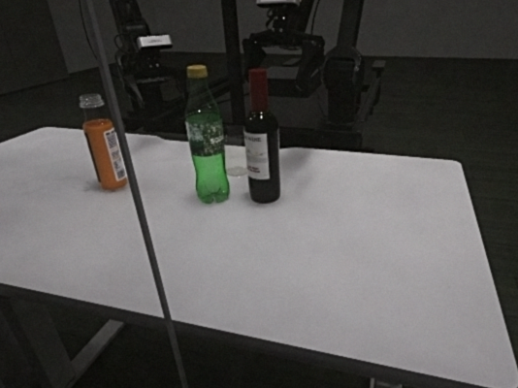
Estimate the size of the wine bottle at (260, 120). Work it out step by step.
Physical size ~ 23.7 cm
Endpoints: (257, 69), (265, 203)
Apparent size = sqrt((265 - 257)**2 + (203 - 69)**2) = 134 px
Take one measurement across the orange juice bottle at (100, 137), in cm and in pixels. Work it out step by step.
Physical size ~ 18.9 cm
Endpoints: (89, 94), (114, 189)
Apparent size = sqrt((114 - 89)**2 + (189 - 94)**2) = 98 px
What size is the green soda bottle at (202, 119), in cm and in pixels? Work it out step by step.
Physical size ~ 23.7 cm
Endpoints: (196, 65), (213, 200)
Apparent size = sqrt((213 - 196)**2 + (200 - 65)**2) = 136 px
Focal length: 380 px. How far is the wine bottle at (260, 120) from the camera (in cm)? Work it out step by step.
Depth = focal length * physical size / apparent size = 380 * 23.7 / 134 = 67.2 cm
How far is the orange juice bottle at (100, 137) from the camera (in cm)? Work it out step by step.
Depth = focal length * physical size / apparent size = 380 * 18.9 / 98 = 73.3 cm
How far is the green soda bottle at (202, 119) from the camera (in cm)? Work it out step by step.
Depth = focal length * physical size / apparent size = 380 * 23.7 / 136 = 66.2 cm
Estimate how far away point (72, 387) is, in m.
1.207
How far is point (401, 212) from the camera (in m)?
0.671
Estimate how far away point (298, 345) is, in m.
0.421
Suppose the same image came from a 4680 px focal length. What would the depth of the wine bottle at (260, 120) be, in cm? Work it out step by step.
Depth = focal length * physical size / apparent size = 4680 * 23.7 / 134 = 827.7 cm
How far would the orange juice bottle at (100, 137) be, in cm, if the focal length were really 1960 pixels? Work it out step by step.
Depth = focal length * physical size / apparent size = 1960 * 18.9 / 98 = 378.0 cm
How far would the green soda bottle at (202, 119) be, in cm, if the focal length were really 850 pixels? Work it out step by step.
Depth = focal length * physical size / apparent size = 850 * 23.7 / 136 = 148.1 cm
